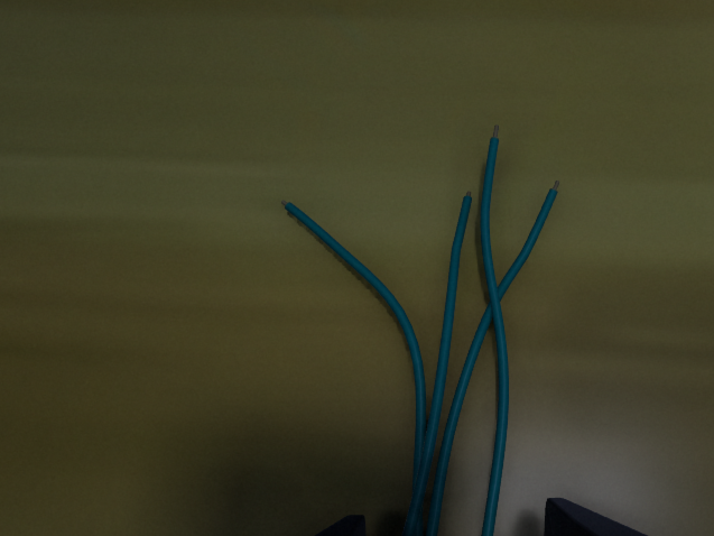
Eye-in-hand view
What's the as-the-crow-flies distance from the point at (x=172, y=501) to the teal blue wire @ (x=413, y=515)? (Unit: m)
About 0.046 m.
How much farther off is the point at (x=386, y=173) than the point at (x=696, y=329)? (Unit: m)
About 0.035 m.
What distance is the teal blue wire @ (x=413, y=515) from the camera at? (Unit: m)
About 0.087 m.
At what distance from the camera does the point at (x=8, y=201) appear? (Unit: m)
About 0.149 m.
So how far away from us is the point at (x=274, y=57) in this picture? (Unit: m)
About 0.163 m.
